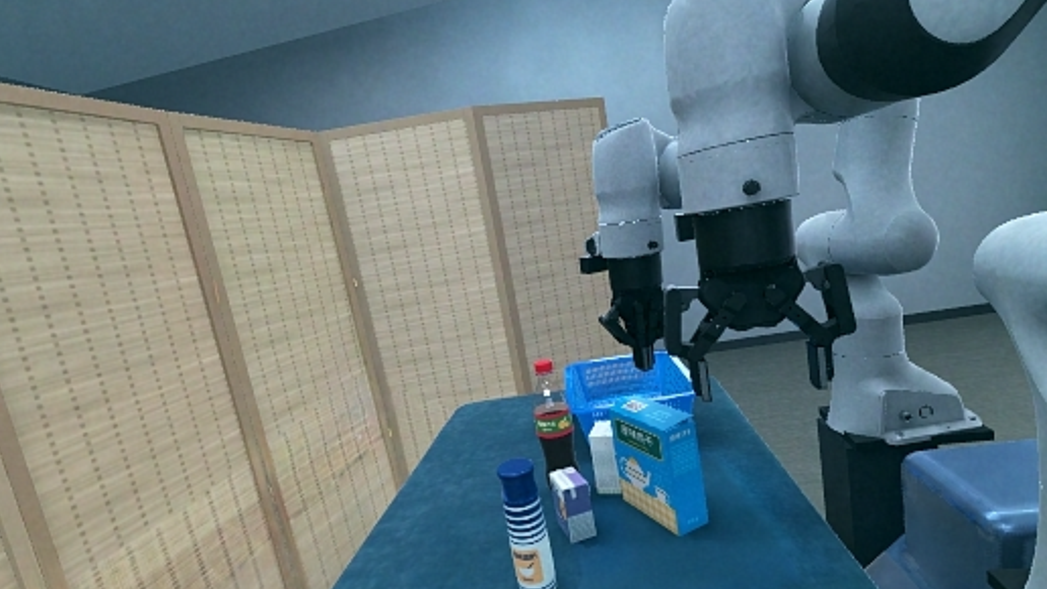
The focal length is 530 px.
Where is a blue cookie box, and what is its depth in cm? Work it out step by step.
Location: (638, 425)
Edge pixels: (649, 400), (669, 529)
Span in the image = sqrt((669 - 649)^2 + (529 - 400)^2) = 131 px
True span ≈ 18.8 cm
Distance from the camera = focal length * true span / span in the image = 530 * 18.8 / 131 = 76.1 cm
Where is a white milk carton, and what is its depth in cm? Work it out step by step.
Location: (601, 470)
Edge pixels: (598, 422), (609, 493)
Span in the image = sqrt((609 - 598)^2 + (493 - 422)^2) = 72 px
True span ≈ 11.9 cm
Distance from the camera = focal length * true span / span in the image = 530 * 11.9 / 72 = 87.6 cm
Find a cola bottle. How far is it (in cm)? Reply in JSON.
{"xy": [550, 401], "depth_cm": 88.4}
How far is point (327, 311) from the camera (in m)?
1.712
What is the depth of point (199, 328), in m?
1.297
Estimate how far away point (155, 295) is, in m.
1.202
